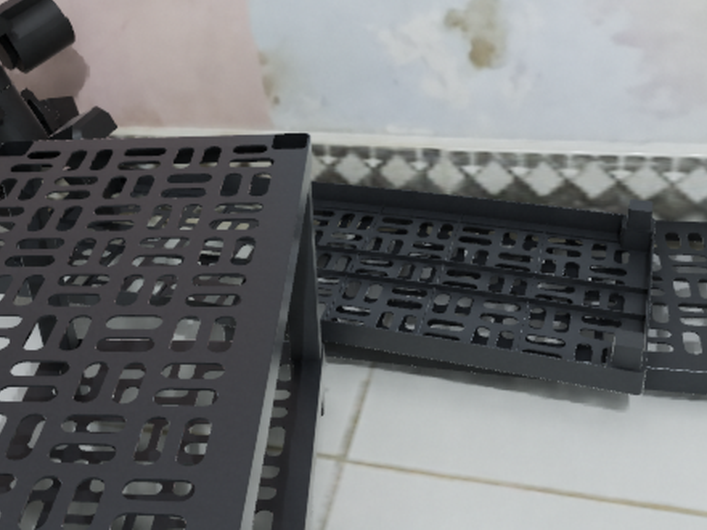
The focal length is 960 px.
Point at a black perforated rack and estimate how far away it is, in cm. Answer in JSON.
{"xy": [436, 206], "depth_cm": 89.8}
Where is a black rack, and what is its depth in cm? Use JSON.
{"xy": [285, 285], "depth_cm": 49.6}
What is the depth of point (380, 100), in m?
0.912
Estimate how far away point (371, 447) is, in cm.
70.5
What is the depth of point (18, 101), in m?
0.888
